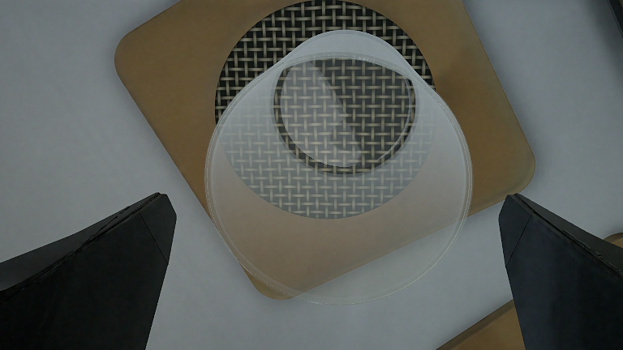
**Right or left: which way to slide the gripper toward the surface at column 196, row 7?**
Looks like left.

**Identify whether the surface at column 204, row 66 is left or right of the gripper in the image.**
Going by the photo, left.

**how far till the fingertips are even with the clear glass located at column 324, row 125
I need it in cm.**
Close to 9.0 cm.

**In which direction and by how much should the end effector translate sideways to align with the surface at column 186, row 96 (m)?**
Close to 0.067 m left.

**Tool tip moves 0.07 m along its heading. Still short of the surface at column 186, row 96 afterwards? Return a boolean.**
True

